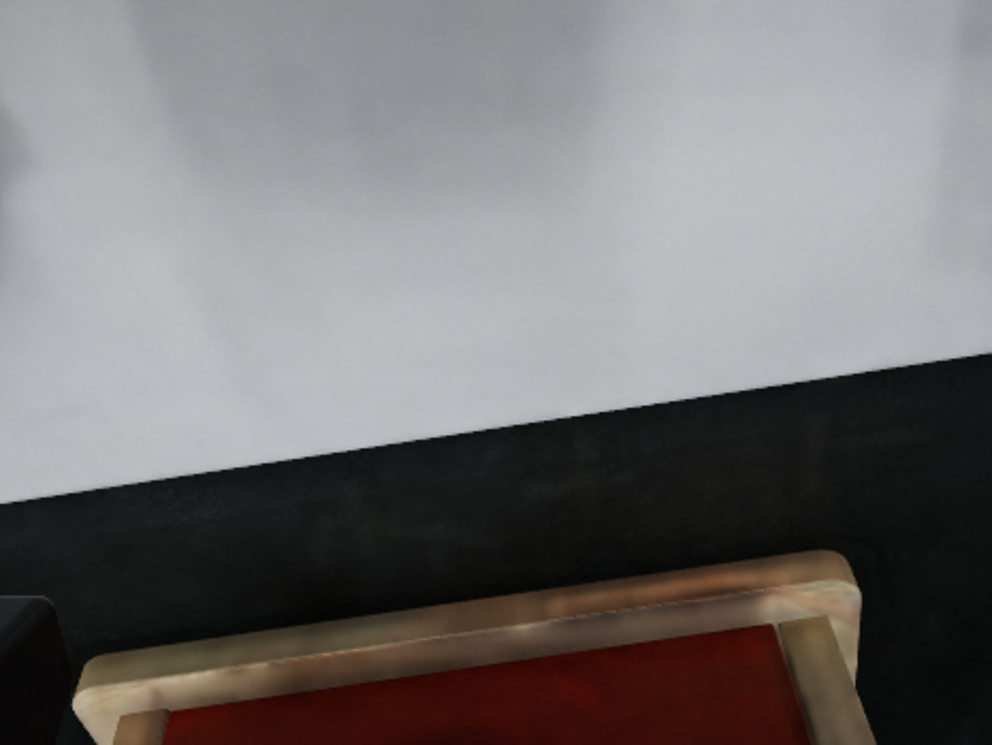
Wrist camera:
you need to point at the spot at (873, 71) - up or down in your camera picture? Reply in plain English. Answer: In my own camera frame, to point at the spot at (873, 71) I have to go up.
What is the full left/right, up/down, forward/back move of the jaws toward the spot at (291, 334)? Give it in inches. Reply in plain English. Answer: For the tool tip to get to the spot at (291, 334), move it 1 in to the left, 0 in up and 3 in forward.
What is the remaining forward travel for the fingers to reach the spot at (257, 30)? Give it in inches. Reply in plain English. Answer: Along the tool axis, the spot at (257, 30) sits beyond the tool tip by 2 in.
As seen by the hand camera, should the hand move up or down to line up on the spot at (257, 30)? Reply in plain English. Answer: In the wrist camera image, pointing straight at the spot at (257, 30) requires the gripper to move up.
